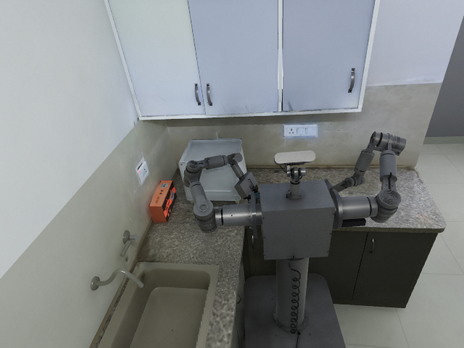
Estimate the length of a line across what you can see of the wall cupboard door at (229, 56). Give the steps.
Physical span ≈ 39.2 cm
Opposite edges: (197, 57), (277, 56)
Apparent span = sqrt((277 - 197)^2 + (57 - 56)^2) = 80 px
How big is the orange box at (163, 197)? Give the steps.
Physical span ≈ 29.7 cm
Opposite edges: (154, 222), (170, 180)
Apparent span = sqrt((170 - 154)^2 + (222 - 180)^2) = 45 px
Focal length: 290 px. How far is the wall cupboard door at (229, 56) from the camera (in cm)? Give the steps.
Distance from the camera = focal length * physical span / apparent span = 290 * 39.2 / 80 = 142.1 cm
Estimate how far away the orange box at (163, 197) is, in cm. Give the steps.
Distance from the camera = focal length * physical span / apparent span = 290 * 29.7 / 45 = 191.4 cm
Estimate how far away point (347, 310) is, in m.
2.159
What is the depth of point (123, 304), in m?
1.403
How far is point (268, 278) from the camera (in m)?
1.950
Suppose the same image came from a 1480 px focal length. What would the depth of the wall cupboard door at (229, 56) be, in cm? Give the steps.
Distance from the camera = focal length * physical span / apparent span = 1480 * 39.2 / 80 = 725.2 cm
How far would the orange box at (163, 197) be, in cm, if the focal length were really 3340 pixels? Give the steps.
Distance from the camera = focal length * physical span / apparent span = 3340 * 29.7 / 45 = 2204.4 cm
